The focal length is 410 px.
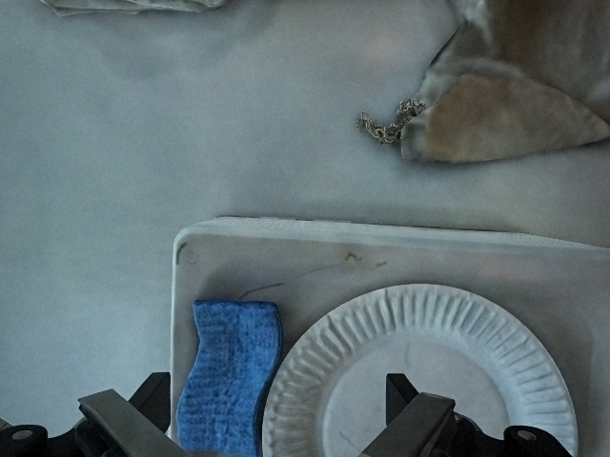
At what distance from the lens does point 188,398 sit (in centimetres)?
29.0

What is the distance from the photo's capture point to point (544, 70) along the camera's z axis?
442 millimetres

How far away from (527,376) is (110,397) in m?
0.295

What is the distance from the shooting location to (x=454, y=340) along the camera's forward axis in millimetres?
310

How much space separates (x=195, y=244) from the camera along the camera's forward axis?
0.298m

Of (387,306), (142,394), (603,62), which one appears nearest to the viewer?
(142,394)

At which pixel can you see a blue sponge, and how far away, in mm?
[236,366], 290 mm

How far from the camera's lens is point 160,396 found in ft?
0.477

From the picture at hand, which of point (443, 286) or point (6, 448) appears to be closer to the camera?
point (6, 448)

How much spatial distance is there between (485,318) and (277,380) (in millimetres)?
157

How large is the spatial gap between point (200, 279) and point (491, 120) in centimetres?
34.1

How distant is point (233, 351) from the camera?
29.1 centimetres

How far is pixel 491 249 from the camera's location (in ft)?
1.014

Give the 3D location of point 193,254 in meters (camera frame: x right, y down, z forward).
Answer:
(-0.083, 0.020, 0.299)

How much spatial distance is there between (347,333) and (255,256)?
87 mm

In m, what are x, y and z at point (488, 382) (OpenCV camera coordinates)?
(0.136, 0.115, 0.312)

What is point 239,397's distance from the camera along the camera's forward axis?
0.290 metres

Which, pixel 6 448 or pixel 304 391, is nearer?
pixel 6 448
